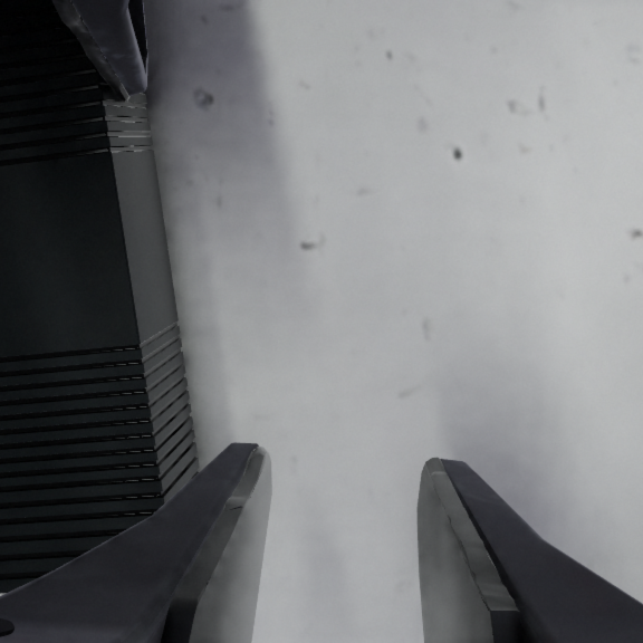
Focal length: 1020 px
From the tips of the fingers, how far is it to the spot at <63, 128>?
That's about 92 mm.
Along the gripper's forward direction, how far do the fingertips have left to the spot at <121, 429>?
36 mm ahead.
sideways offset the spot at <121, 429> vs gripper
Something like 46 mm left.
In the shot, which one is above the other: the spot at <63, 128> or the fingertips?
The spot at <63, 128> appears above the fingertips in the shot.
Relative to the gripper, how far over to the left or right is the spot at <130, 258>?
44 mm left to line up with the spot at <130, 258>.
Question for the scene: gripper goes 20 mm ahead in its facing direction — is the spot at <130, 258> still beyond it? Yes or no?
Yes
